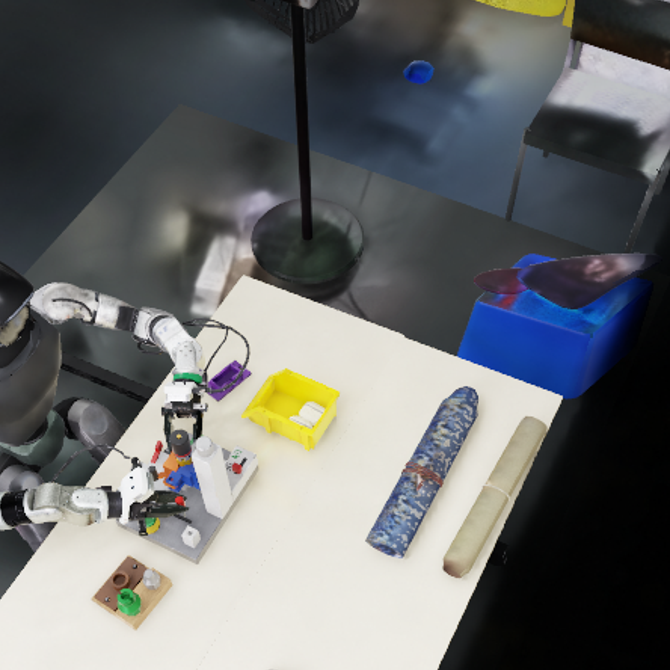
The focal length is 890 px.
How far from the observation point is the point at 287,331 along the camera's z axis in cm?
205.2

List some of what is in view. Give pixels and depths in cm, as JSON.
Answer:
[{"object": "blue patterned cloth roll", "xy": [412, 497], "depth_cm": 173.3}, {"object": "beige cloth roll", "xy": [471, 525], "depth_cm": 169.5}, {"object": "yellow bin", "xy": [275, 415], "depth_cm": 181.1}]

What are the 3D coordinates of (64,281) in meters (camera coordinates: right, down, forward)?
(-0.942, -0.174, 3.156)

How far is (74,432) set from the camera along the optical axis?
204.4 cm

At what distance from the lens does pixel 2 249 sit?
10.674 feet

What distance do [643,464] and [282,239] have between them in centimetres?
143.8

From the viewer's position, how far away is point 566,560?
2.475 m

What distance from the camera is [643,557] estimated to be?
2.480 m

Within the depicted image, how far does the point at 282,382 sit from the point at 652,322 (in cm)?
161.6

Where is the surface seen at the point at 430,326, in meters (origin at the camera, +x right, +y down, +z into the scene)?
(0.317, -0.017, 3.017)

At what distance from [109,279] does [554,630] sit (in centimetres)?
188.5

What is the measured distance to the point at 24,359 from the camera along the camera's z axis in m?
1.645

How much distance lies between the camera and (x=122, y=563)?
5.478 ft

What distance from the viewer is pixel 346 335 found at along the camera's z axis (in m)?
2.043
